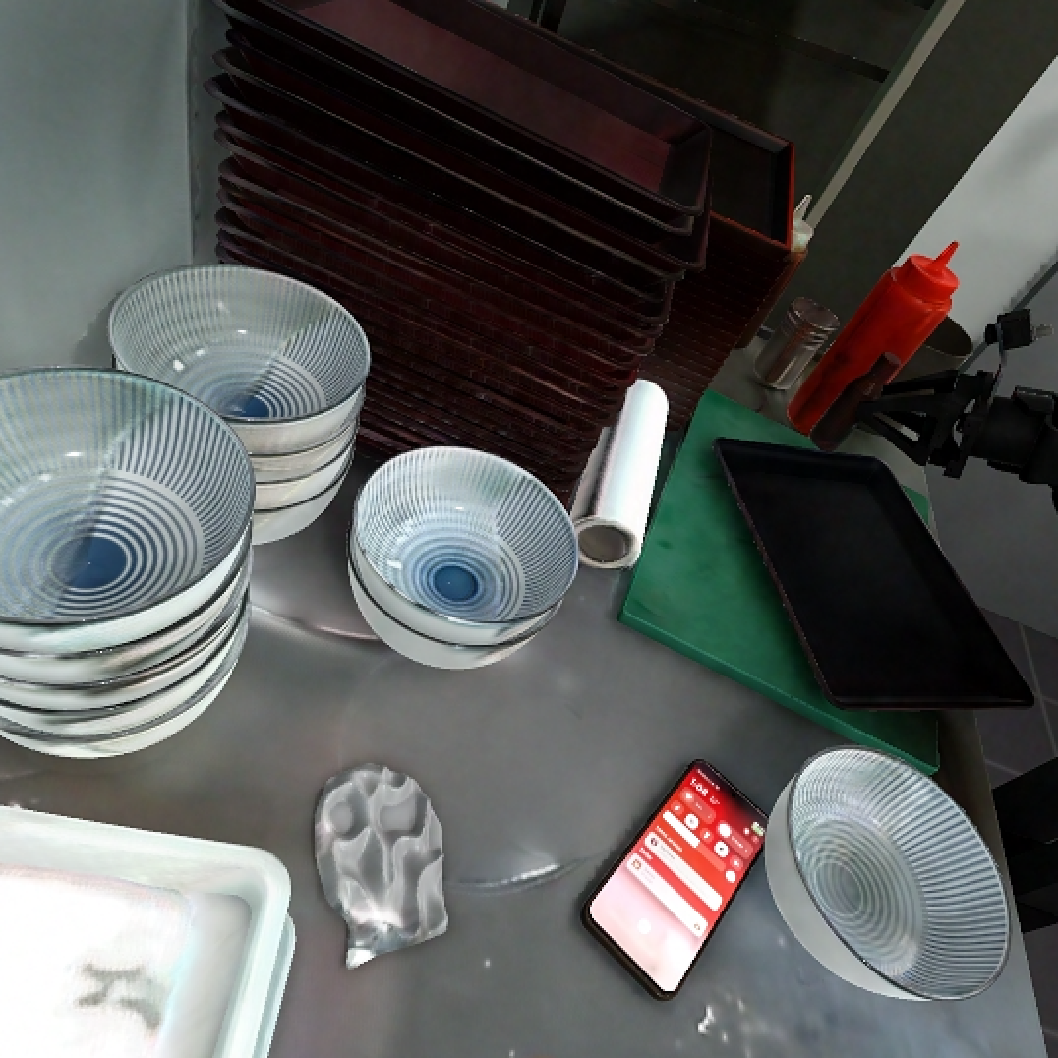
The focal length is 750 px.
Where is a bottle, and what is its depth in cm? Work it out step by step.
Pixel: (832, 437)
Edges: (818, 447), (875, 375)
Span in pixels = √((875 - 818)² + (447 - 375)²) = 92 px
Real span ≈ 8.7 cm
Depth = focal length × real span / span in pixels = 750 × 8.7 / 92 = 70.9 cm
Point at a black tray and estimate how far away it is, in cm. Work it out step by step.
Pixel: (862, 614)
Edges: (769, 442), (938, 709)
Span in pixels = √((938 - 769)² + (709 - 442)²) = 316 px
Real span ≈ 31.7 cm
Depth = focal length × real span / span in pixels = 750 × 31.7 / 316 = 75.2 cm
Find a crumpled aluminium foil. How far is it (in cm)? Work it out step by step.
Pixel: (390, 840)
Edges: (354, 769), (408, 945)
Span in pixels = √((408 - 354)² + (945 - 769)²) = 184 px
Real span ≈ 10.9 cm
Depth = focal length × real span / span in pixels = 750 × 10.9 / 184 = 44.4 cm
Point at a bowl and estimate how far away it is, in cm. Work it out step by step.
Pixel: (427, 565)
Edges: (357, 493), (564, 596)
Span in pixels = √((564 - 357)² + (596 - 493)²) = 231 px
Real span ≈ 15.6 cm
Depth = focal length × real span / span in pixels = 750 × 15.6 / 231 = 50.6 cm
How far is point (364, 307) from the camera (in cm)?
53.4
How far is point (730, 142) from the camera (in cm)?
84.0
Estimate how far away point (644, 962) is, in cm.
46.5
